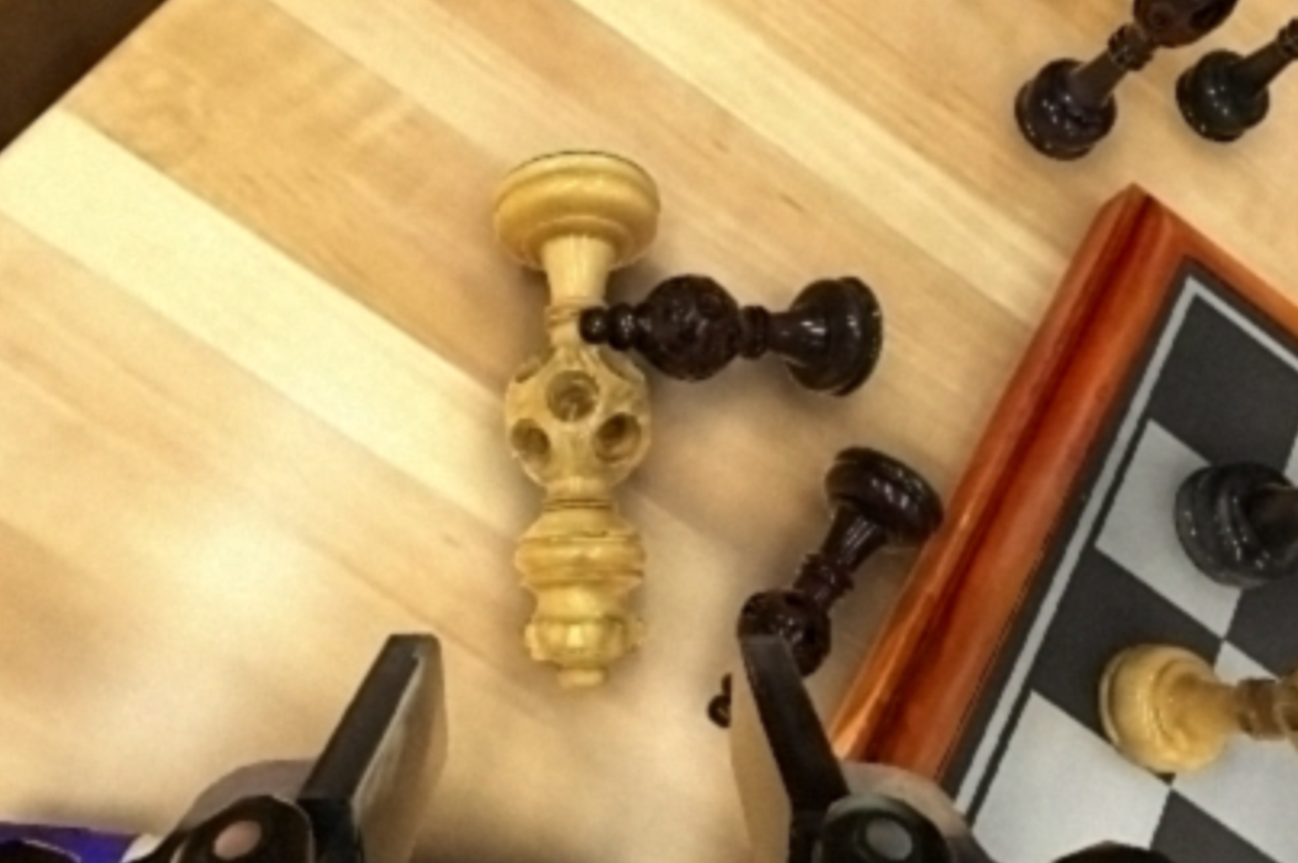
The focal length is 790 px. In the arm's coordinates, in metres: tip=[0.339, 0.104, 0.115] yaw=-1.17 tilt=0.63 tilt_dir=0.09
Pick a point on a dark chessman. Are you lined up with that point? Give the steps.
Dark chessman: at (877, 497)
Spot straight below the gripper: (547, 683)
Error right in the image ≈ 0.067 m
Error up in the image ≈ 0.039 m
Image right, in the arm's axes = (cos(yaw), sin(yaw)) = (cos(-1.17), sin(-1.17)) = (0.390, -0.921)
Image up, in the arm's axes = (-sin(yaw), cos(yaw)) = (0.921, 0.390)
Move = error right * image right + error up * image up = 0.067 * (0.390, -0.921) + 0.039 * (0.921, 0.390) = (0.062, -0.046) m
New position = tip + move = (0.339, 0.104) + (0.062, -0.046) = (0.401, 0.058) m
Distance to move = sqrt(0.062^2 + (-0.046)^2) = 0.077 m
Lined up (within 0.02 m)? 0.077 >= 0.02, so no
